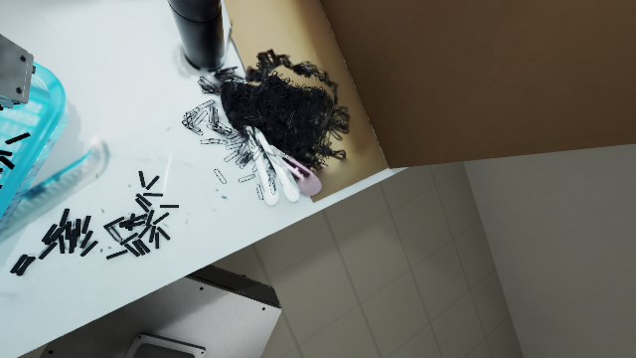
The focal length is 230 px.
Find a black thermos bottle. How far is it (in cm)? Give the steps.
Pixel: (209, 39)
Edges: (179, 36), (223, 32)
Size in the image = sqrt((223 - 179)**2 + (36 - 32)**2) = 44 px
Real size ~ 5.9 cm
Depth = focal length * real size / size in the image = 230 * 5.9 / 44 = 30.8 cm
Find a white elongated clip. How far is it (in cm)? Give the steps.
Pixel: (286, 186)
Edges: (260, 131), (295, 200)
Size in the image = sqrt((295 - 260)**2 + (200 - 131)**2) = 77 px
Real size ~ 13.9 cm
Depth = focal length * real size / size in the image = 230 * 13.9 / 77 = 41.5 cm
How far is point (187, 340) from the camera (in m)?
0.660
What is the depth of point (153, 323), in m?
0.633
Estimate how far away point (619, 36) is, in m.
0.177
